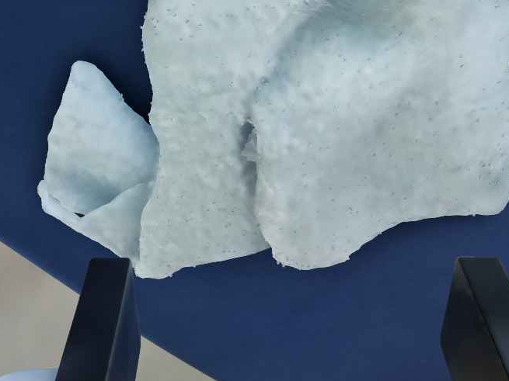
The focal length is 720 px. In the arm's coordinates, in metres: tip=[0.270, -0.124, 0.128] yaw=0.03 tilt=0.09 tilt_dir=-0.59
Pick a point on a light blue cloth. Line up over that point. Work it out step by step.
Light blue cloth: pixel (378, 102)
Going straight down, the gripper lands at: (259, 127)
Error right in the image ≈ 0.033 m
Error up in the image ≈ 0.003 m
Image right, in the arm's axes = (cos(yaw), sin(yaw)) = (cos(0.03), sin(0.03)) = (1.000, 0.030)
Image up, in the arm's axes = (-sin(yaw), cos(yaw)) = (-0.030, 1.000)
Move = error right × image right + error up × image up = 0.033 × (1.000, 0.030) + 0.003 × (-0.030, 1.000) = (0.033, 0.004) m
Target = tip + move = (0.270, -0.124) + (0.033, 0.004) = (0.303, -0.120) m
Distance to move = √(0.033² + 0.004²) = 0.033 m
Lined up to begin with (within 0.02 m)? 0.033 ≥ 0.02, so no
